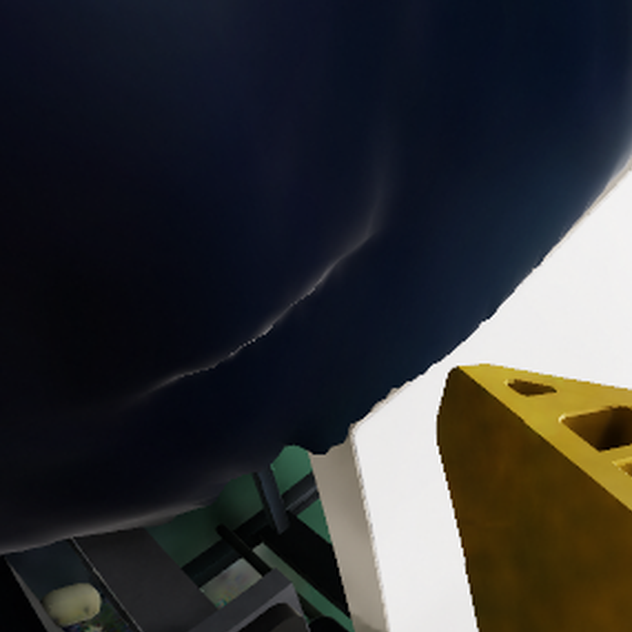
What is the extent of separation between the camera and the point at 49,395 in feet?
0.665

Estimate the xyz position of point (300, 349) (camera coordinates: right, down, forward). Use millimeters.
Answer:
(-5, 12, 251)

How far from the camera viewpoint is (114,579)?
41.0cm

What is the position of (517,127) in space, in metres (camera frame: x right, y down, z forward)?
(0.093, -0.081, 0.303)

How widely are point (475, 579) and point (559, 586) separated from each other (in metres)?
0.023

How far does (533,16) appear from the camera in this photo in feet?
0.960

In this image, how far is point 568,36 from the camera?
0.994ft

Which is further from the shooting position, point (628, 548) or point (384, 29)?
point (384, 29)

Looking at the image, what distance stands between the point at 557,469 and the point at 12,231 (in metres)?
0.147

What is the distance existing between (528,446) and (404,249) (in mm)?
208

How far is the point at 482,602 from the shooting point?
0.301 ft

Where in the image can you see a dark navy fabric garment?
[185,200]

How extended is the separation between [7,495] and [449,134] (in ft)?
0.736

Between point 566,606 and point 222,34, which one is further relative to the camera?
point 222,34

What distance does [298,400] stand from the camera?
0.853ft

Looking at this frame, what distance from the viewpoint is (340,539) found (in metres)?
0.371

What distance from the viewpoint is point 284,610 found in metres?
0.294
